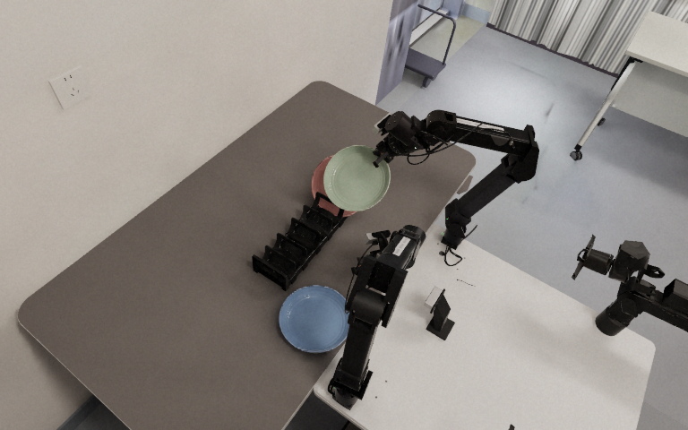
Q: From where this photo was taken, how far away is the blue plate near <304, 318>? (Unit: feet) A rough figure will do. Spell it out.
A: Four feet.
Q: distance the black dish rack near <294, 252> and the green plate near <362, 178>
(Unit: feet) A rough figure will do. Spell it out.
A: One foot.
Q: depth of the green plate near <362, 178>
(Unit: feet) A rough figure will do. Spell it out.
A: Five feet.
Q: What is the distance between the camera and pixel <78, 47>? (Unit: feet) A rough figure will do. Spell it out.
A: Three feet.
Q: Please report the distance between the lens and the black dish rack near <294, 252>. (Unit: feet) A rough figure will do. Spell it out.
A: Five feet.
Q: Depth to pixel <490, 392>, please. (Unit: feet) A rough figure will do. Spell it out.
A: Four feet.
